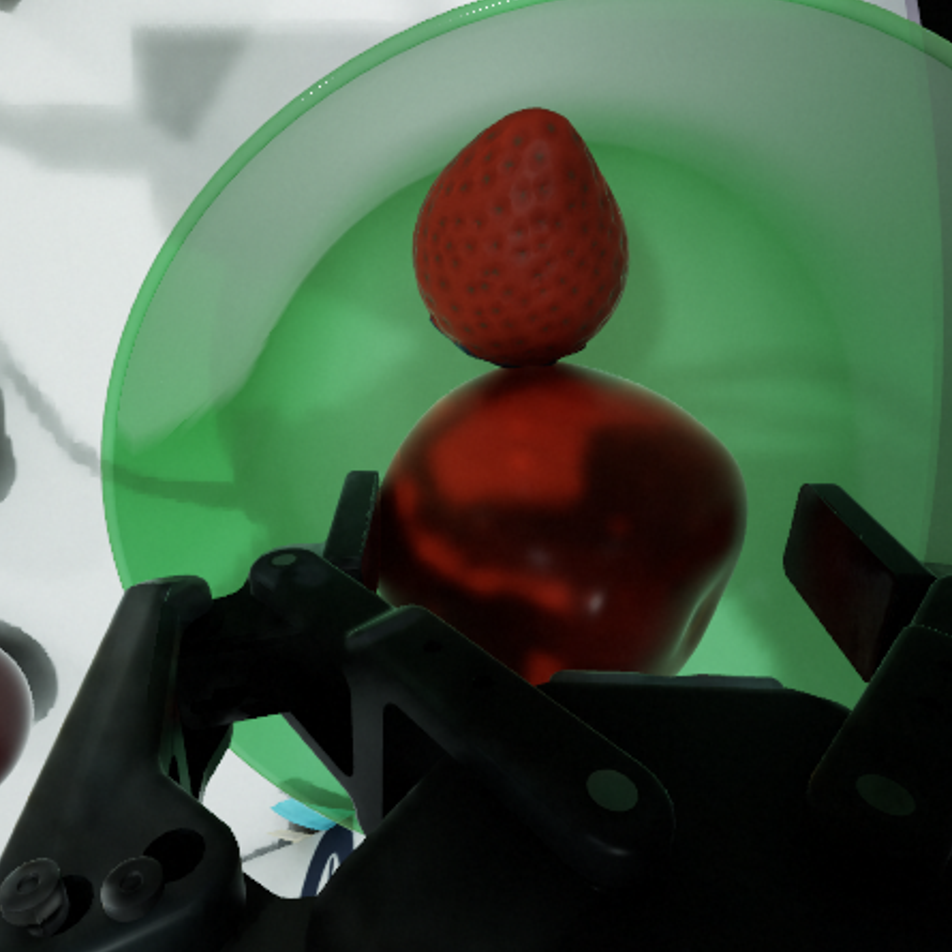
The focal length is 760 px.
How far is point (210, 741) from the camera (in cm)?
11.4
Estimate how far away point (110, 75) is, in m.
0.163
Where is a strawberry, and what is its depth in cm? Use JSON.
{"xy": [516, 289], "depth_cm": 13.7}
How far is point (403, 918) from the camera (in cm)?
6.8
